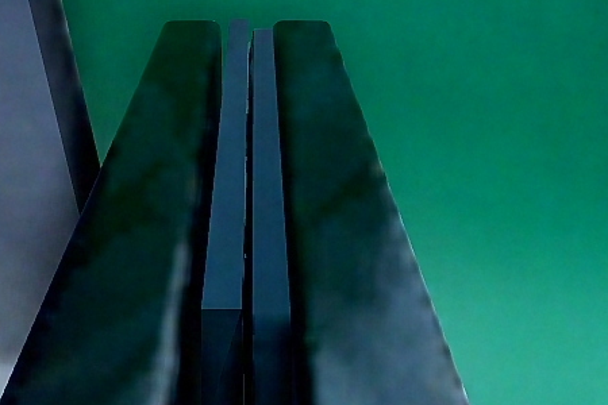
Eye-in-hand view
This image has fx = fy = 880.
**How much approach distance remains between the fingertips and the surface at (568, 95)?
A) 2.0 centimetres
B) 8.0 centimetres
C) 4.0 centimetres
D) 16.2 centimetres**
B

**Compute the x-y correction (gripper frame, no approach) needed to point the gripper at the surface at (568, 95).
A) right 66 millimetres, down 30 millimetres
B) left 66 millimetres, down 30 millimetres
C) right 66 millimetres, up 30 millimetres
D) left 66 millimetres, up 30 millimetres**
A

